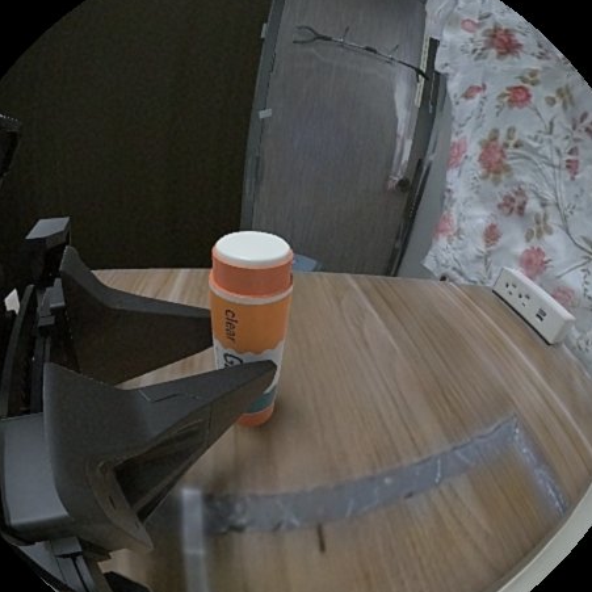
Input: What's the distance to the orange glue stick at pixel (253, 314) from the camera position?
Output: ~3.0 inches.
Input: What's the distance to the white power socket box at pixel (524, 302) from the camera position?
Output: ~10.5 inches.
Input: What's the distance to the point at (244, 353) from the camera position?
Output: ~3.3 inches.
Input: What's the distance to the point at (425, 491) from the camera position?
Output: ~3.5 inches.
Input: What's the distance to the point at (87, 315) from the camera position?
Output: ~2.7 inches.
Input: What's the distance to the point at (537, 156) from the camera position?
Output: ~9.9 inches.
